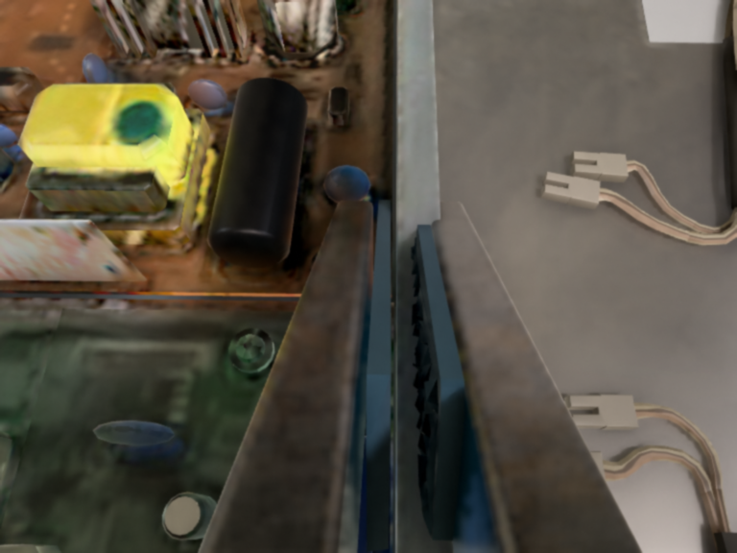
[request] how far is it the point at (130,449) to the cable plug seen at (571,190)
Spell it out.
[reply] One hundred eleven millimetres
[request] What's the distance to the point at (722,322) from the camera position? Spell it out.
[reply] One hundred twenty-one millimetres
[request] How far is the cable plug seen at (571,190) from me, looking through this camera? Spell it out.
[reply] One hundred thirty millimetres
